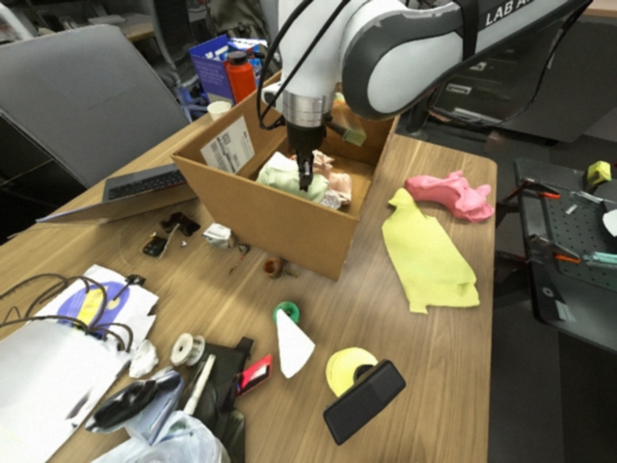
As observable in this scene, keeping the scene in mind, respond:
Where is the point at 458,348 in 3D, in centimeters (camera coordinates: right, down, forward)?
(31.7, 24.7, 42.2)

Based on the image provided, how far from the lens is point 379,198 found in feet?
2.144

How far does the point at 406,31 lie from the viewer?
18.8cm

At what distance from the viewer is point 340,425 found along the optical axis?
0.176 metres

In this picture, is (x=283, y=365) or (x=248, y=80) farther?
(x=248, y=80)

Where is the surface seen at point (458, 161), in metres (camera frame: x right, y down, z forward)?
(0.563, -0.263, 0.751)

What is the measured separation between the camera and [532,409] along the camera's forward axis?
0.884 meters

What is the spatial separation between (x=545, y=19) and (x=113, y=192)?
996 millimetres

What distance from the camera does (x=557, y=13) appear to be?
0.194m

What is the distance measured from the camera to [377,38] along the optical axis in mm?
194

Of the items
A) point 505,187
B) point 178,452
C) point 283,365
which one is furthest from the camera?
point 505,187

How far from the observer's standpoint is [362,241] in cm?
56.5

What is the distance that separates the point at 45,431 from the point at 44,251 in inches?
17.97

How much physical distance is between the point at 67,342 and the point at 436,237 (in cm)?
86.8

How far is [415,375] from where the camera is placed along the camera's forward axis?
39.7 cm

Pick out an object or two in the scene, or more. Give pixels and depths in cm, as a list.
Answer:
- white spool (189,353): 37.5 cm
- yellow cloth (432,254): 53.7 cm
- laptop (174,185): 46.3 cm
- white folded card (292,342): 37.5 cm
- pink cloth (462,204): 56.4 cm
- yellow spray bottle (371,394): 18.6 cm

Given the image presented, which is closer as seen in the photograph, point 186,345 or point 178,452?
point 178,452

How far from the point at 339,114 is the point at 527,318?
151.0cm
